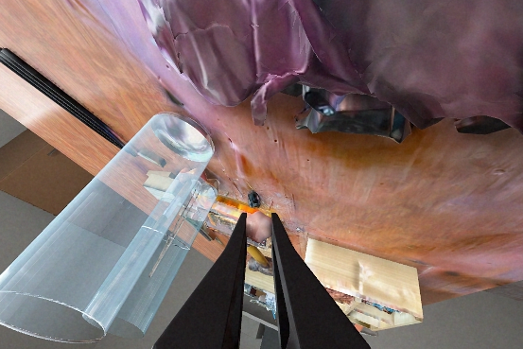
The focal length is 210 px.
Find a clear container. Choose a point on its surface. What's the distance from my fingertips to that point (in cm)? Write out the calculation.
Where the fingertips would meet: pixel (259, 219), depth: about 12.9 cm
Clear container: pixel (65, 273), depth: about 10.7 cm
Forward = object depth - fingertip depth = 10.7 - 12.9 = -2.2 cm
Right of the fingertips: about -10.1 cm
Down from the fingertips: about 2.1 cm
Distance = sqrt(forward^2 + right^2 + down^2) = sqrt((-2.2)^2 + (-10.1)^2 + 2.1^2) = 10.5 cm
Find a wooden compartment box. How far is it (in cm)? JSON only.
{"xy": [383, 273], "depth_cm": 26.5}
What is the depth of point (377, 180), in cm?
16.1
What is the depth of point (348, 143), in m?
0.143
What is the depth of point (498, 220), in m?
0.150
